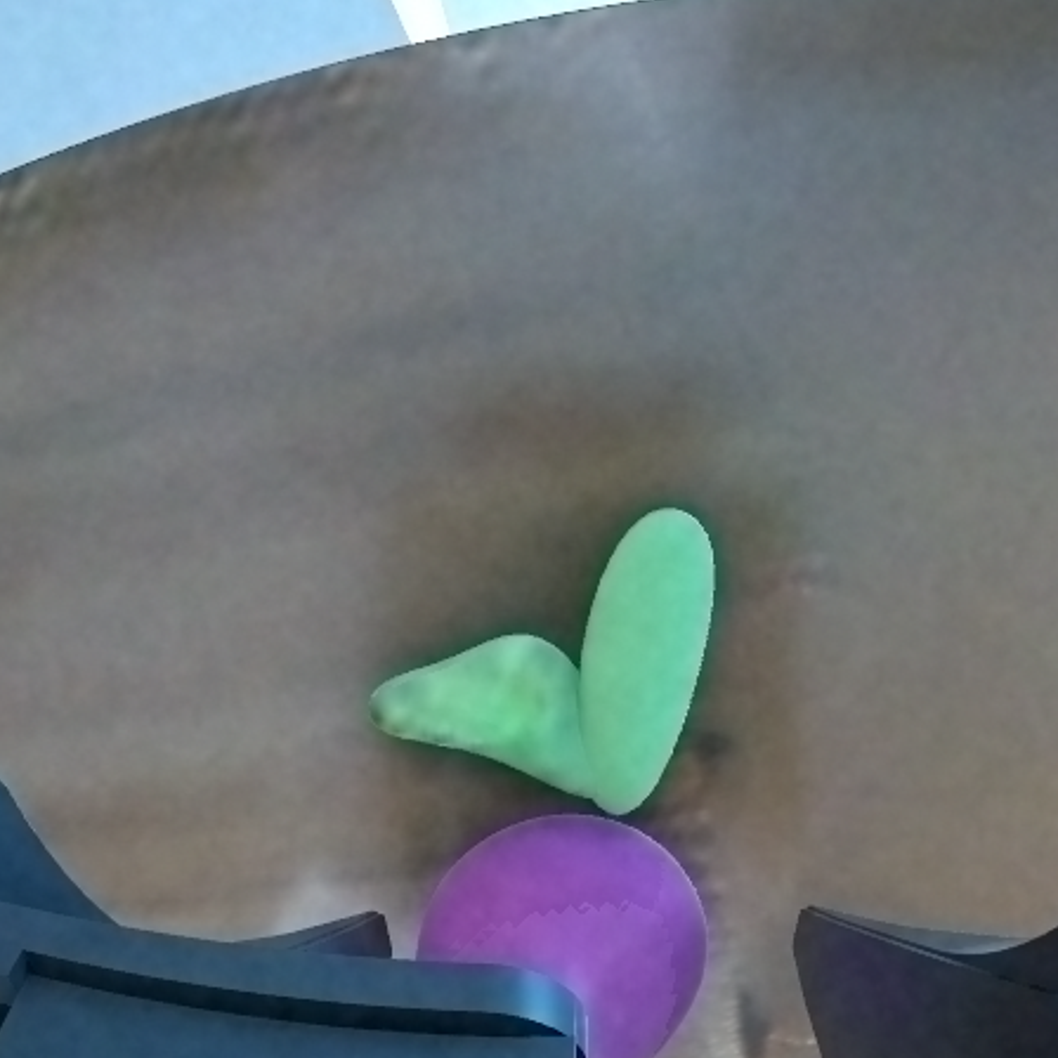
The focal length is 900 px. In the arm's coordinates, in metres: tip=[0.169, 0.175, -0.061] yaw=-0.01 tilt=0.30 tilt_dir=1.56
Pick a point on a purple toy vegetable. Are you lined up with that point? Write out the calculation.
Purple toy vegetable: at (648, 671)
Going straight down, the gripper lands at: (591, 894)
Offset right in the picture ≈ 0.008 m
Offset up in the picture ≈ 0.052 m
Picture right, in the arm's axes = (cos(yaw), sin(yaw)) = (cos(-0.01), sin(-0.01)) = (1.000, -0.010)
Picture up, in the arm's axes = (-sin(yaw), cos(yaw)) = (0.010, 1.000)
Move = offset right × picture right + offset up × picture up = 0.008 × (1.000, -0.010) + 0.052 × (0.010, 1.000) = (0.009, 0.052) m
Goal = tip + move = (0.169, 0.175) + (0.009, 0.052) = (0.178, 0.227) m
Length of the move = √(0.009² + 0.052²) = 0.053 m
Lined up (within 0.02 m)? 0.053 ≥ 0.02, so no
